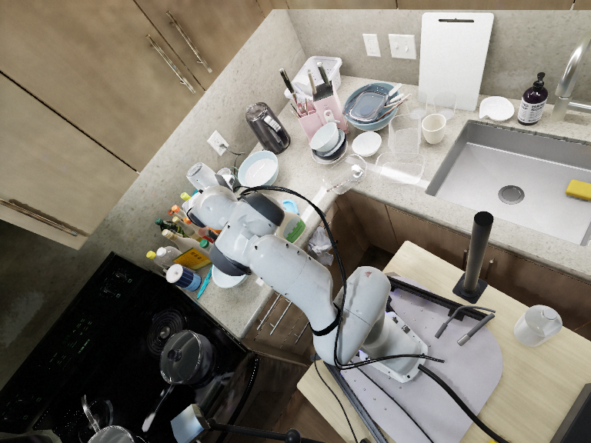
the large light blue bowl at pixel (253, 157) z distance from camera (m): 1.63
depth at the spot at (485, 81) (m): 1.32
closer to camera (the spot at (228, 217) vs the spot at (399, 204)): spot at (228, 217)
the white cutting board at pixel (453, 71) range from camera (m): 1.29
the spot at (589, 94) z-depth (m): 1.13
